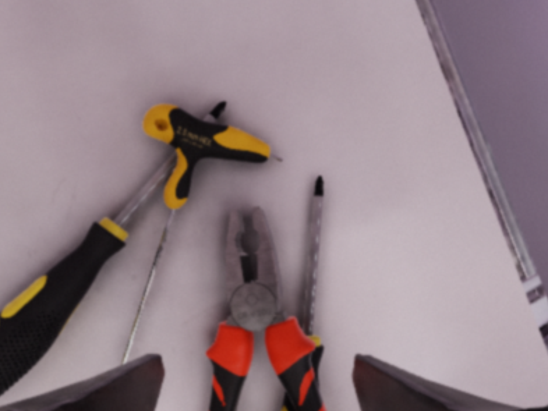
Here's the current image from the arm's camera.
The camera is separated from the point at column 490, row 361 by 25.6 centimetres.
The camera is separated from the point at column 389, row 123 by 25.6 centimetres.
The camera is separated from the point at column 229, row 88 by 22.7 centimetres.
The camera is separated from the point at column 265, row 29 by 23.8 centimetres.
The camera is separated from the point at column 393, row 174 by 25.2 centimetres.
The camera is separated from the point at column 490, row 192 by 29.4 centimetres.
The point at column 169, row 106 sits 18.9 centimetres from the camera.
